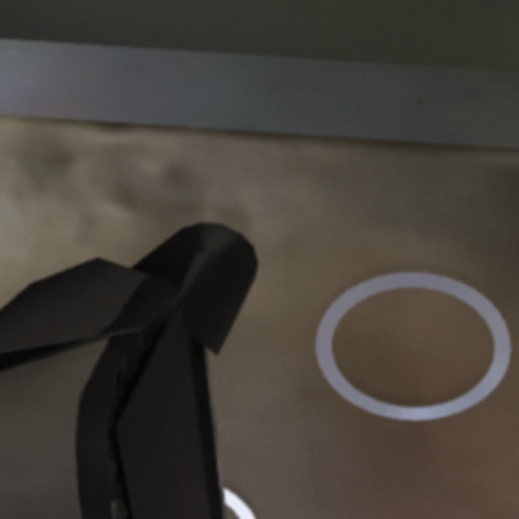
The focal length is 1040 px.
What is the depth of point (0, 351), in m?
0.09
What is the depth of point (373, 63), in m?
0.14
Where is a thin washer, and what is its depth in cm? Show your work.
Position in the image: (334, 317)
Endpoints: (315, 346), (509, 346)
Apparent size = 509 - 315 = 194 px
Actual size ≈ 2.6 cm
Distance = focal length · actual size / apparent size = 1040 · 2.6 / 194 = 13.9 cm
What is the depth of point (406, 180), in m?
0.12
